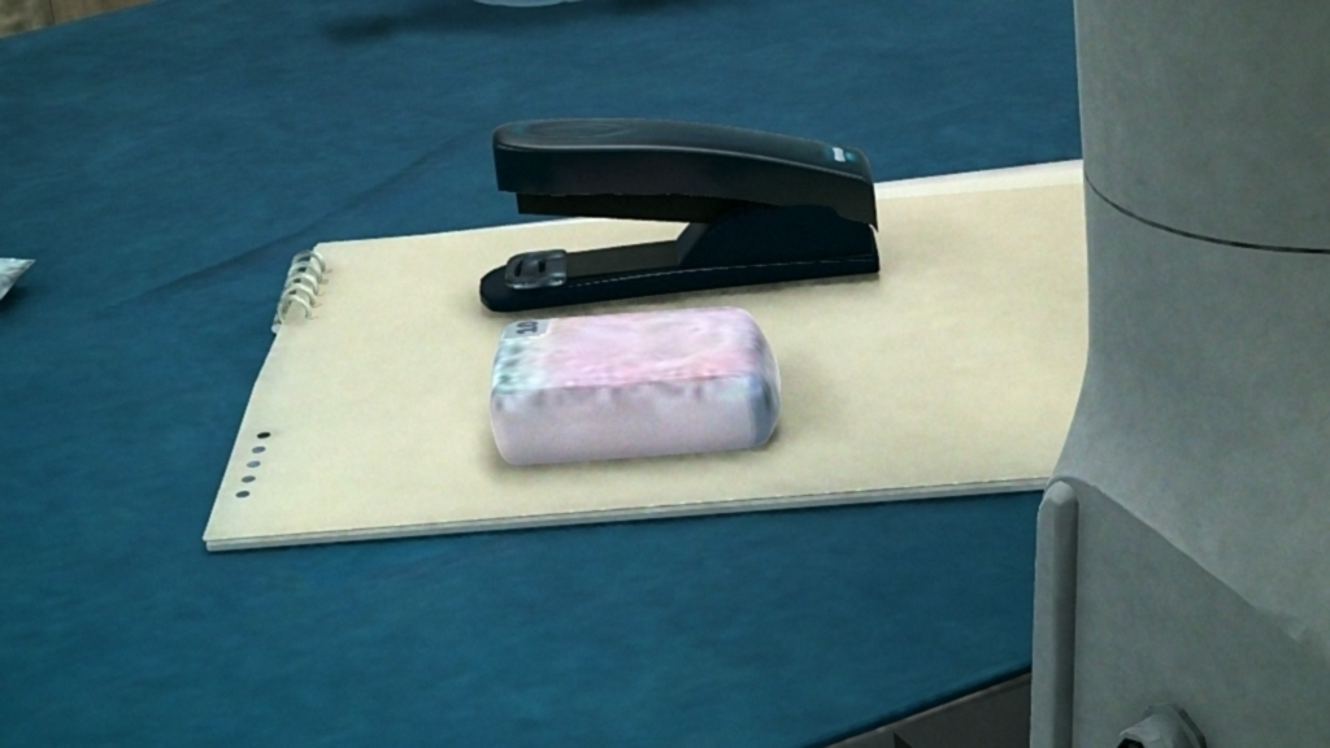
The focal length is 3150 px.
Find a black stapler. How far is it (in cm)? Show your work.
Position in the image: (821, 198)
Edges: (533, 215), (873, 184)
Size in pixels = sqrt((873 - 533)^2 + (215 - 184)^2) = 341 px
Real size: about 10.4 cm
Depth = focal length * real size / size in pixels = 3150 * 10.4 / 341 = 96.1 cm
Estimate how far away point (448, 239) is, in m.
1.035
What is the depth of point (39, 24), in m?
1.596
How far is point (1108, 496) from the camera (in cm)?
62.1
